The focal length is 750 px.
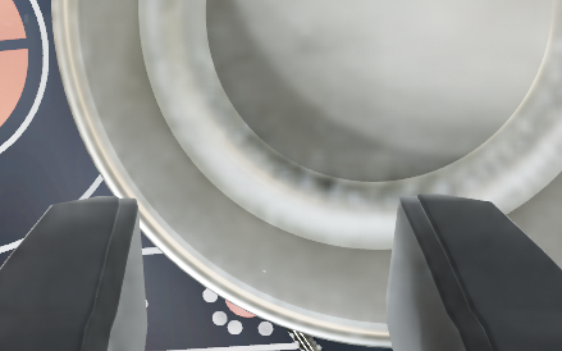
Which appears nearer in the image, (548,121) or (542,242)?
(542,242)

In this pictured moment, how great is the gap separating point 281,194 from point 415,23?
51mm

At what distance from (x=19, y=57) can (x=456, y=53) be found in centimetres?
10.6

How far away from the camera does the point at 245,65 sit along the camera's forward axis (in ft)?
0.585

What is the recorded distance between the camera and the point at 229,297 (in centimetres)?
13.5

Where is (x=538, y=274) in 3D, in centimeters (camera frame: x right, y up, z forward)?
(2.9, -1.1, 8.6)

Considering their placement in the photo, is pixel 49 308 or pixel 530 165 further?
pixel 530 165

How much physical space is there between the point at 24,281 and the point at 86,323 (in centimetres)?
1.1

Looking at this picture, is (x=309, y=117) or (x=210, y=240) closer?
(x=210, y=240)

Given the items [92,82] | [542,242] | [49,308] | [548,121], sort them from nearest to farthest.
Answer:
[49,308]
[92,82]
[542,242]
[548,121]

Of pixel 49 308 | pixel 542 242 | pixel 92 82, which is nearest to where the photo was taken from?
pixel 49 308

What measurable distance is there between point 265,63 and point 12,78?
0.063 m

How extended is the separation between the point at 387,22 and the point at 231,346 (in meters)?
0.090

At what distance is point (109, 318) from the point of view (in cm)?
7.6

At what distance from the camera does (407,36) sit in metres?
0.177

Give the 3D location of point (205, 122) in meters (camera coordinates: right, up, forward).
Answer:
(-0.018, 0.013, 0.179)

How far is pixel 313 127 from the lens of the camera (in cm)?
18.1

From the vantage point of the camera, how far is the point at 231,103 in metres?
0.180

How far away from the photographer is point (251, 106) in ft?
0.590

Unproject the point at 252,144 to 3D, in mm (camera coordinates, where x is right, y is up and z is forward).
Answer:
(-7, 8, 181)

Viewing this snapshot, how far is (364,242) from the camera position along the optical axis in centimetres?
17.8

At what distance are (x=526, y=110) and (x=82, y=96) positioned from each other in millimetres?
105

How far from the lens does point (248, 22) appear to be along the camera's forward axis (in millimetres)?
177
